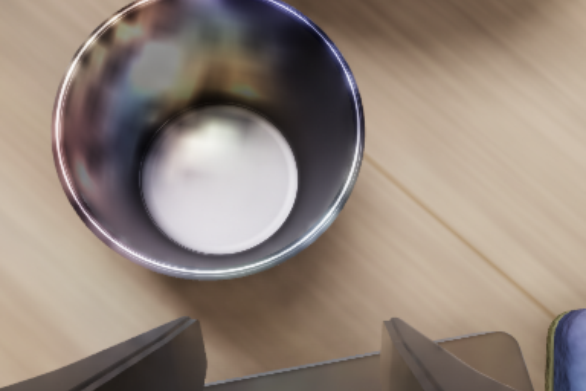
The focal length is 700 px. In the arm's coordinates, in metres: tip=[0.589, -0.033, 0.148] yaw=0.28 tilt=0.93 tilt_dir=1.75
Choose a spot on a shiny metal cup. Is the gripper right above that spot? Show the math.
Shiny metal cup: pixel (167, 148)
Going straight down, the gripper lands at: (269, 342)
Gap right in the image: about -0.033 m
Gap up in the image: about 0.058 m
Image right, in the arm's axes = (cos(yaw), sin(yaw)) = (cos(0.28), sin(0.28)) = (0.961, 0.276)
Image up, in the arm's axes = (-sin(yaw), cos(yaw)) = (-0.276, 0.961)
Move = gap right * image right + gap up * image up = -0.033 * (0.961, 0.276) + 0.058 * (-0.276, 0.961) = (-0.048, 0.047) m
Target = tip + move = (0.589, -0.033) + (-0.048, 0.047) = (0.541, 0.014) m
Distance to move = sqrt((-0.048)^2 + 0.047^2) = 0.067 m
Lined up (within 0.02 m)? 0.067 >= 0.02, so no
